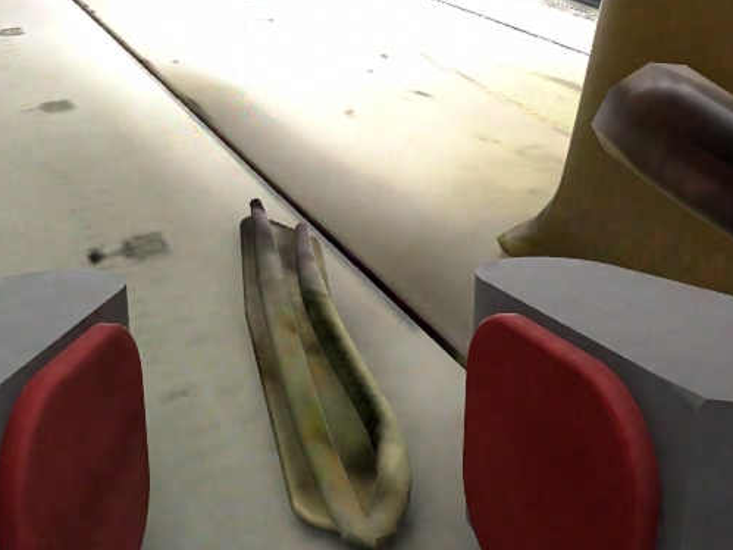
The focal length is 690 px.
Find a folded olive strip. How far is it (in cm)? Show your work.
Position in the image: (315, 378)
Edge pixels: (263, 387), (365, 363)
Size in pixels = √((365 - 263)² + (387 - 363)²) = 105 px
Real size ≈ 2.0 cm
Distance from the camera = focal length × real size / size in pixels = 690 × 2.0 / 105 = 13.1 cm
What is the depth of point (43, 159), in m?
0.21
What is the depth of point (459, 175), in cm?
20.7
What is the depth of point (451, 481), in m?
0.12
